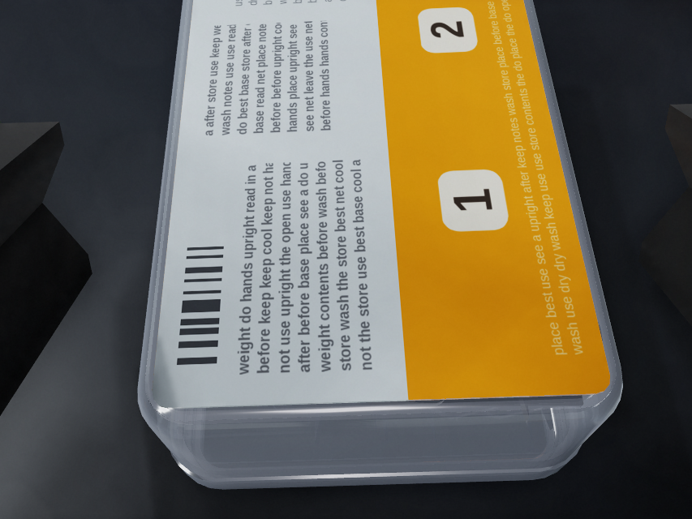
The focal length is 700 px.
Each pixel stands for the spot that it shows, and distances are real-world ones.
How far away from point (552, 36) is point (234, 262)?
3.68 inches

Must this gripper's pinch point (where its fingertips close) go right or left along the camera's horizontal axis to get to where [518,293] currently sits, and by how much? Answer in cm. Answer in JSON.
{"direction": "right", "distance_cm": 1.8}

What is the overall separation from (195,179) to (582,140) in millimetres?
76

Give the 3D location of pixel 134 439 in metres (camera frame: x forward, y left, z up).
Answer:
(0.104, 0.032, -0.027)

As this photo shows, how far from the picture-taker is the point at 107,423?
0.105 meters

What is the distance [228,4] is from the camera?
106 millimetres

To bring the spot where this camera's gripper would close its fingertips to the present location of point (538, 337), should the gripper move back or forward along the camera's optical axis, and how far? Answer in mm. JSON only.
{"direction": "back", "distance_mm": 22}

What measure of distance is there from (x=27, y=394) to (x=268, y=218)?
0.052m

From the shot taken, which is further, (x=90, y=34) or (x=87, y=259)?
(x=90, y=34)

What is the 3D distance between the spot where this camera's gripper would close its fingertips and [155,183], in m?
0.045

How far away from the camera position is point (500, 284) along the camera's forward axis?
8.2 cm

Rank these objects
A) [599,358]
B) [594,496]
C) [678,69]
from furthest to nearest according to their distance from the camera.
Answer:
[678,69] > [594,496] > [599,358]

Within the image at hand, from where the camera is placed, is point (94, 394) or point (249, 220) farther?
point (94, 394)

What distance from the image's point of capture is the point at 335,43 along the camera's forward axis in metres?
0.101

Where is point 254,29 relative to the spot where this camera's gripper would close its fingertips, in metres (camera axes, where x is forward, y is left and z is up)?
(0.003, 0.016, 0.020)

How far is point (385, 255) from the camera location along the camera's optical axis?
8.4 centimetres

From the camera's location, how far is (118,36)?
0.145 metres

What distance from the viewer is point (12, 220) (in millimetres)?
78

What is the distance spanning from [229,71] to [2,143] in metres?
0.034

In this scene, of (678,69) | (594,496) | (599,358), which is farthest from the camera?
(678,69)

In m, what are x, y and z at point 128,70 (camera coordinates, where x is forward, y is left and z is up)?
(0.141, 0.044, 0.038)

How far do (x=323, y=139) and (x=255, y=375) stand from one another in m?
0.034

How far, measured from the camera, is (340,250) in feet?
0.276

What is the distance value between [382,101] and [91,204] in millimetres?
60

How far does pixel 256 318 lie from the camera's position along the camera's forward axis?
8.0cm

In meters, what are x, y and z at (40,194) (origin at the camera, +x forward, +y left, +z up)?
(0.085, 0.038, 0.008)

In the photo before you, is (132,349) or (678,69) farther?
(678,69)
